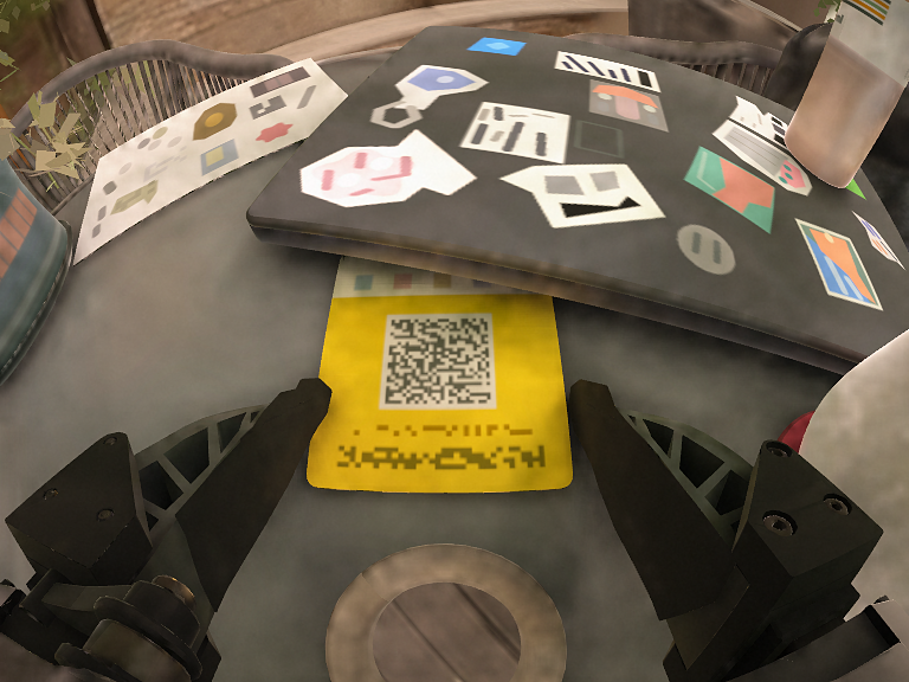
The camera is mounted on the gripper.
left/right shift for the white sticker card at x=244, y=130: 13 cm to the left
left or right from the fingertips to the potted green plant at x=47, y=264: Left
tool-frame planar gripper move to the black laptop at x=563, y=161: 5 cm to the right; 8 cm up
